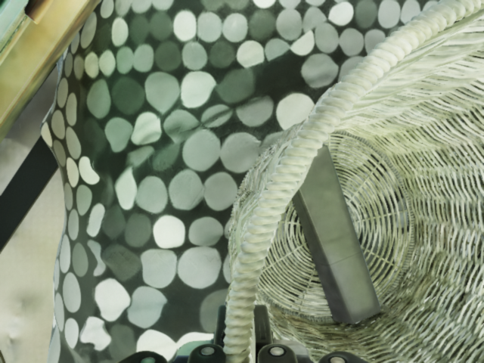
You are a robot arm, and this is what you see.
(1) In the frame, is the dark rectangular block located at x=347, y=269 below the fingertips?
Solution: No.
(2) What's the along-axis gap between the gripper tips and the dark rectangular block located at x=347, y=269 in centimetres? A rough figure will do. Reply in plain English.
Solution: Approximately 21 cm.
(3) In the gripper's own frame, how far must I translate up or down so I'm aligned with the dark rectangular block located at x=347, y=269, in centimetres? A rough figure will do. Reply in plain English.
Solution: The gripper should go 4 cm down.
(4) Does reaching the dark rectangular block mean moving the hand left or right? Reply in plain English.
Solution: Looks like right.
